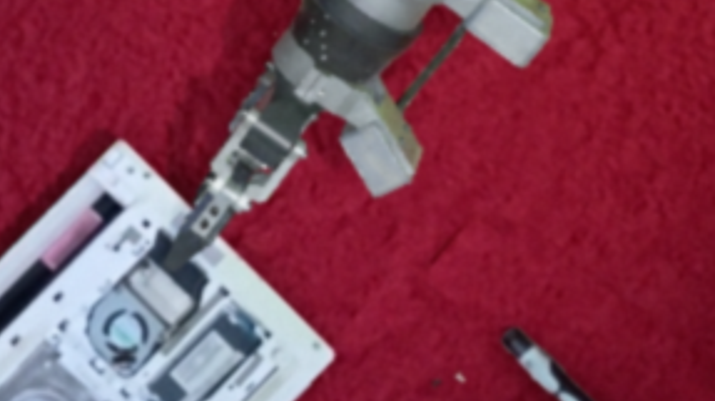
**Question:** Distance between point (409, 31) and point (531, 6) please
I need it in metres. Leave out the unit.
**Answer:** 0.07

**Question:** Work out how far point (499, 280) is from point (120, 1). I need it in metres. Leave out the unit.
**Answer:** 0.29

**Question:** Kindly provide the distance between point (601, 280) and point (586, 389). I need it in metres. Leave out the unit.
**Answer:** 0.07

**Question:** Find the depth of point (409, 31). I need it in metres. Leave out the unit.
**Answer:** 1.30

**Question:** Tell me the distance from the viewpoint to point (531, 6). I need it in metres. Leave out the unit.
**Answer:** 1.29

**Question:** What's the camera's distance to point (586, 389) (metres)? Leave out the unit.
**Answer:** 1.41

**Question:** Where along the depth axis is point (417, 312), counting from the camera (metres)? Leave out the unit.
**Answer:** 1.42

